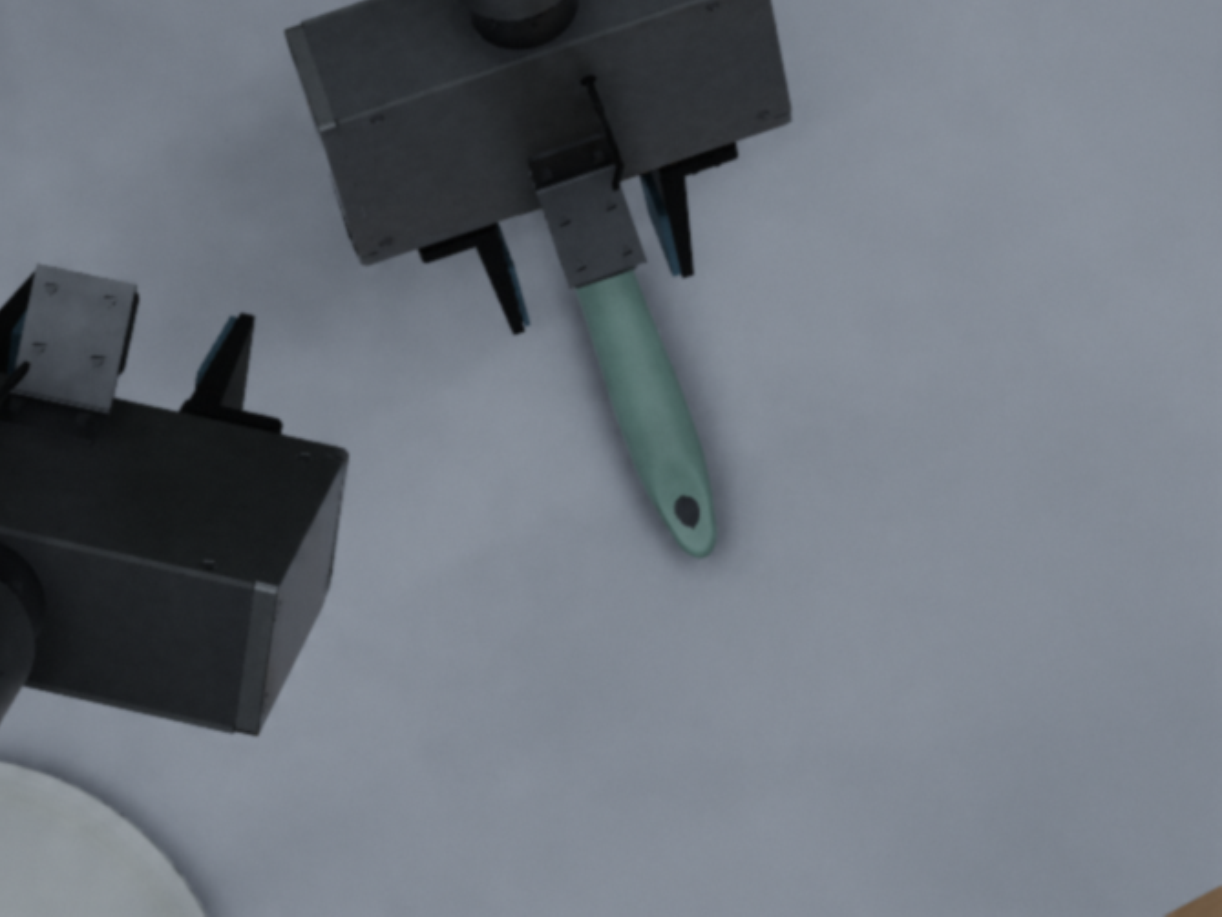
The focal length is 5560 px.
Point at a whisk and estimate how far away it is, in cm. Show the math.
Position in the image: (654, 430)
Endpoints: (621, 430), (688, 405)
Span in pixels = sqrt((688 - 621)**2 + (430 - 405)**2) = 72 px
True span ~ 2.5 cm
Distance = focal length * true span / span in pixels = 5560 * 2.5 / 72 = 193.1 cm
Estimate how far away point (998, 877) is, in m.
1.956
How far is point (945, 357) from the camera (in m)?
1.983
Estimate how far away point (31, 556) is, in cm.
139.6
